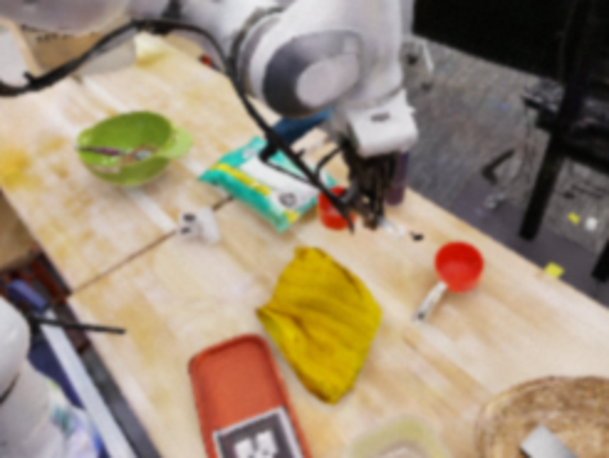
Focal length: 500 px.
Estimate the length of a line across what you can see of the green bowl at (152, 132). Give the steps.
Physical size ~ 18.8 cm
Opposite edges: (86, 170), (175, 126)
Size in the image = sqrt((175 - 86)**2 + (170 - 126)**2) = 99 px
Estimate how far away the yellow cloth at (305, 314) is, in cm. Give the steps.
Physical size ~ 16.1 cm
Opposite edges: (272, 292), (367, 356)
Size in the image = sqrt((367 - 272)**2 + (356 - 292)**2) = 115 px
Depth = focal length * physical size / size in the image = 500 * 16.1 / 115 = 70.0 cm
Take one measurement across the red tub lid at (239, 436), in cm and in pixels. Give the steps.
Physical size ~ 11.7 cm
Opposite edges: (205, 448), (296, 417)
Size in the image = sqrt((296 - 205)**2 + (448 - 417)**2) = 96 px
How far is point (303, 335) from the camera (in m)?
0.719
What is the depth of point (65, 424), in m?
0.637
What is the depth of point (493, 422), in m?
0.551
